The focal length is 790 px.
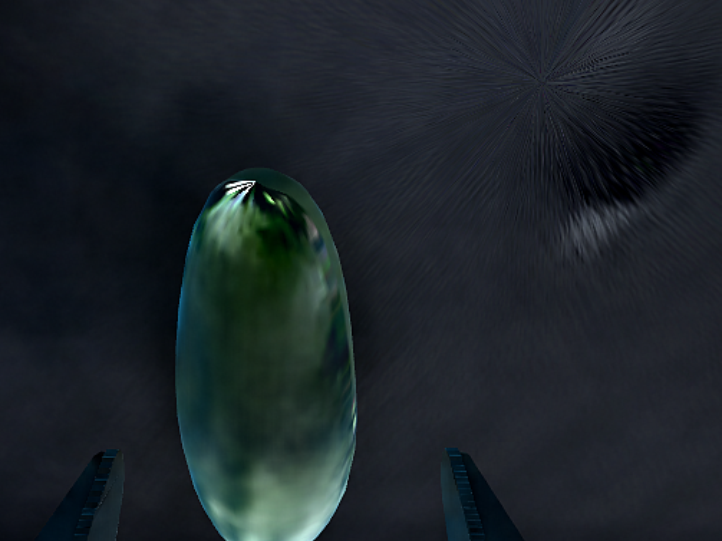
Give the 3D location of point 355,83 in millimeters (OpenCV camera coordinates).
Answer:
(-1, -26, 110)

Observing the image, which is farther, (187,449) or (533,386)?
(533,386)

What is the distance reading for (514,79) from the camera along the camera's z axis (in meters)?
0.112

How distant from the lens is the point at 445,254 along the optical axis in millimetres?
124

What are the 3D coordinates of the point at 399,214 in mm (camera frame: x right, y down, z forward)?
(6, -9, 120)

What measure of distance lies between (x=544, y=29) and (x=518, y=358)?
54mm

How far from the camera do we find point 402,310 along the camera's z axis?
0.128 meters

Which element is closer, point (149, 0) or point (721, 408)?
point (149, 0)

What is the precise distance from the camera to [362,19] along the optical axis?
106mm

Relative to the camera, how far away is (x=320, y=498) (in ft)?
0.387

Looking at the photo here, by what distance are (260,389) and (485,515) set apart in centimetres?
3.1

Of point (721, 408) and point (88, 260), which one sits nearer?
point (88, 260)

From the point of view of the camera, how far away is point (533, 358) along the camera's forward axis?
0.135 meters

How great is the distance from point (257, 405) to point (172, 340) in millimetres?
35

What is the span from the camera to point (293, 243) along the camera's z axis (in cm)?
8.8

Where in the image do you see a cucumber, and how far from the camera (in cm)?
[264, 297], 8.9 cm

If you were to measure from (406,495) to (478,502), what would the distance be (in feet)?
0.165

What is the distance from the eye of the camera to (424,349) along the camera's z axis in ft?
0.434
